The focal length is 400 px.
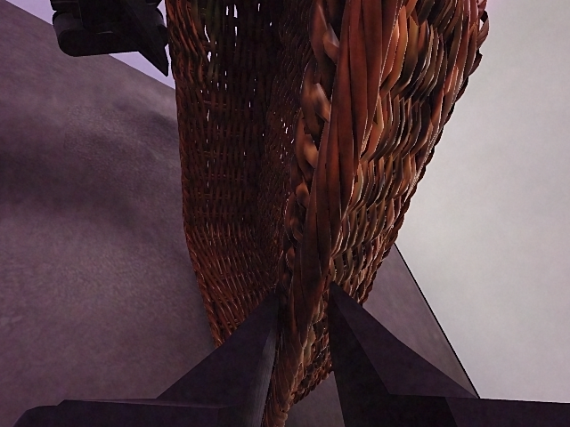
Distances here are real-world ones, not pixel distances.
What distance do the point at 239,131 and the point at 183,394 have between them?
22.7cm

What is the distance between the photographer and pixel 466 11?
0.338 feet

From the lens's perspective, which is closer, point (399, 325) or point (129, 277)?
point (129, 277)

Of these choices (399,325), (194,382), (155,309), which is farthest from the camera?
(399,325)

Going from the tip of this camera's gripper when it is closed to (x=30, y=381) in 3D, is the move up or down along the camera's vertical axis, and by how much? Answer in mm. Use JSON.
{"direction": "down", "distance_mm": 71}

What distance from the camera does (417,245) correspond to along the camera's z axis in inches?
28.44

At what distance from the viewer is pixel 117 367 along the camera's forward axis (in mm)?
269

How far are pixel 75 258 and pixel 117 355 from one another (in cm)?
8.4

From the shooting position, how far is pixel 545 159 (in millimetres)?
597

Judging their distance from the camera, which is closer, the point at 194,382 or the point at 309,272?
the point at 194,382

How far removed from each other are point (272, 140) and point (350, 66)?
192 mm

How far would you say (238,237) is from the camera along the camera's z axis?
33.9cm

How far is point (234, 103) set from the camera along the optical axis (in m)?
0.264

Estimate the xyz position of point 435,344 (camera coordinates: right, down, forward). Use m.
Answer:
(0.223, 0.195, 0.587)

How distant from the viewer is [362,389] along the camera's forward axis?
0.296ft

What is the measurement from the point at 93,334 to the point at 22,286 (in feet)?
0.186

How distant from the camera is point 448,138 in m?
0.742

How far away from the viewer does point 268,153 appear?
0.267m

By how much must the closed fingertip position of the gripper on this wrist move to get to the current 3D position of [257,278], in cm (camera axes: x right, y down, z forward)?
(-2.5, 2.4, 18.2)

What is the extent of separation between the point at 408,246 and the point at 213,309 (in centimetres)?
52.7

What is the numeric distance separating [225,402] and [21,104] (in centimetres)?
41.1

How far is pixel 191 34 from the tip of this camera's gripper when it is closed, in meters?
0.176

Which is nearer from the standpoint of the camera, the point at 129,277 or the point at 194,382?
the point at 194,382

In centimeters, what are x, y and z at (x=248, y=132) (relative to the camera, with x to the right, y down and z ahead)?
(-2.6, -5.6, 27.6)

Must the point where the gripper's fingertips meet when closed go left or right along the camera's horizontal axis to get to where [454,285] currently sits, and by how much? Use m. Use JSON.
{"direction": "right", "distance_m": 0.274}

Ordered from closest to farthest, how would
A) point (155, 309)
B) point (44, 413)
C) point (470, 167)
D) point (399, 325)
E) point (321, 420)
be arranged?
point (44, 413) < point (155, 309) < point (321, 420) < point (399, 325) < point (470, 167)

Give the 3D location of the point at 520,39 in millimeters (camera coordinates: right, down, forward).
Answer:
(411, -304, 690)
